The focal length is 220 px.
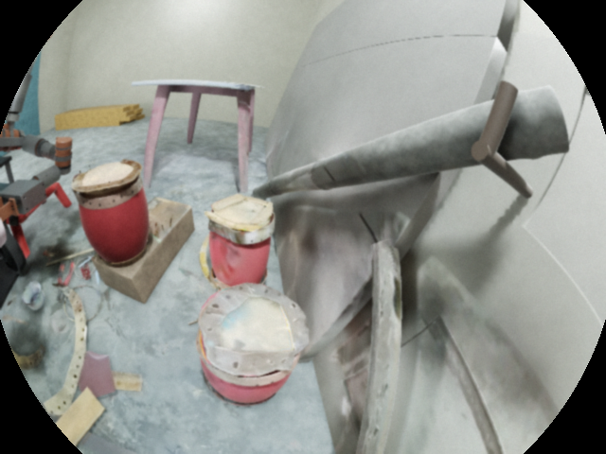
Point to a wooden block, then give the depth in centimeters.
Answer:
(175,229), 59.5 centimeters

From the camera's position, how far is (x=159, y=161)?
1.12 meters

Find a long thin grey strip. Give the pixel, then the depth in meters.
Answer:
(381,340), 0.245 meters

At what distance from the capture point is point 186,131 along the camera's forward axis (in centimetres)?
172.1

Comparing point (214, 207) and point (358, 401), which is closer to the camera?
point (358, 401)

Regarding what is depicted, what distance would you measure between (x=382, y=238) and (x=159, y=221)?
0.62m

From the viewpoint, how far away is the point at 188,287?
547mm

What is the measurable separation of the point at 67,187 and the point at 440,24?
1581 millimetres

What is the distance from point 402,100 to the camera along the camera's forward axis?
0.997ft

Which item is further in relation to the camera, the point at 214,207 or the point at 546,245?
the point at 214,207

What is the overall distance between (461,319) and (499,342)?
0.205 ft

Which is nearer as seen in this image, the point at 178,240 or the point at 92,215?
the point at 92,215

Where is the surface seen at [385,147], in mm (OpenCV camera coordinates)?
(95, -92, 227)

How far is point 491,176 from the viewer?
0.20 m

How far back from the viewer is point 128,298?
1.445ft

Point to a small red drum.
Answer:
[121,246]

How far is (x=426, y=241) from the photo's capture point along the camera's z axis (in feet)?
0.95

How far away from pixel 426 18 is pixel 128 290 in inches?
36.58

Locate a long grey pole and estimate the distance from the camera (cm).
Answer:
(453, 146), 15.5 cm

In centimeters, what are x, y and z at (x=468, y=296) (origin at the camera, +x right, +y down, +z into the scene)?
(20.4, 8.6, 20.6)

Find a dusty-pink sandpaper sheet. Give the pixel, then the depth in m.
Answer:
[101,365], 0.268 m

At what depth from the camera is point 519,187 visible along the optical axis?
136mm
